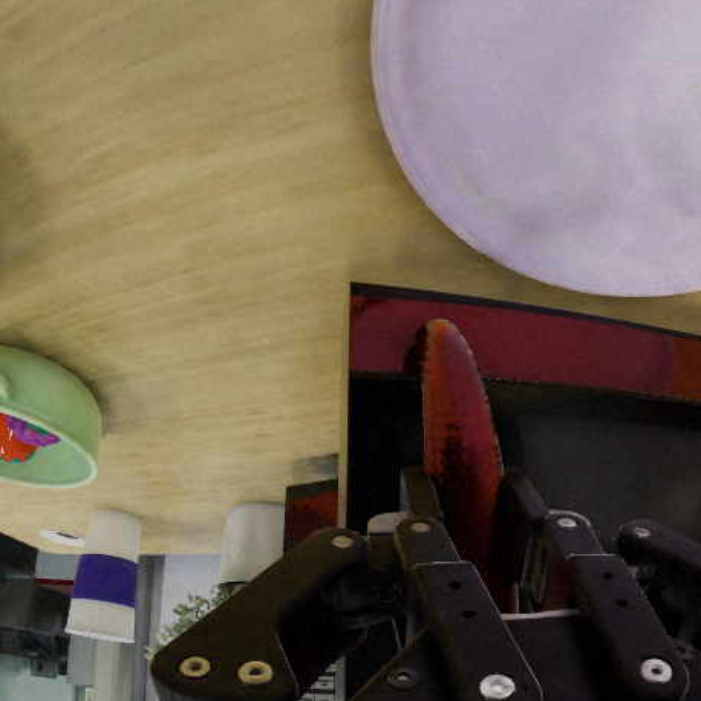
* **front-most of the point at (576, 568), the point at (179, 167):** The point at (576, 568)
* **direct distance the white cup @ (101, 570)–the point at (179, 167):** 53.3 centimetres
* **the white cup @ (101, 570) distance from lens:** 58.0 centimetres
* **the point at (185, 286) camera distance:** 30.2 centimetres
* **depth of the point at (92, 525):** 62.0 centimetres
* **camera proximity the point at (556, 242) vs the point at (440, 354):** The point at (440, 354)
